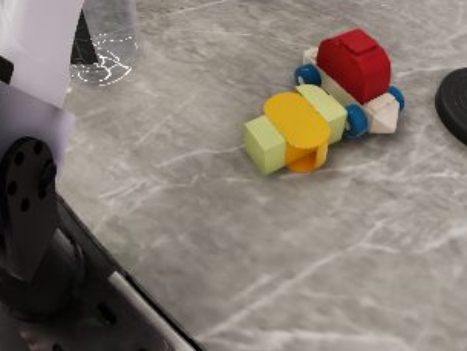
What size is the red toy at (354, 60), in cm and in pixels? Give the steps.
True size ≈ 6.7 cm
Edge pixels: (330, 38), (387, 89)
Size in the image = √((387 − 330)² + (89 − 38)²) = 76 px
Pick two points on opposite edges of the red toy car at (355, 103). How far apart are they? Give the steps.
True size ≈ 10.7 cm
Edge pixels: (293, 72), (396, 124)
Size in the image = √((396 − 293)² + (124 − 72)²) = 115 px
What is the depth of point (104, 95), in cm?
39.6
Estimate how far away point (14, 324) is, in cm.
21.4
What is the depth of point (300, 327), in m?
0.26
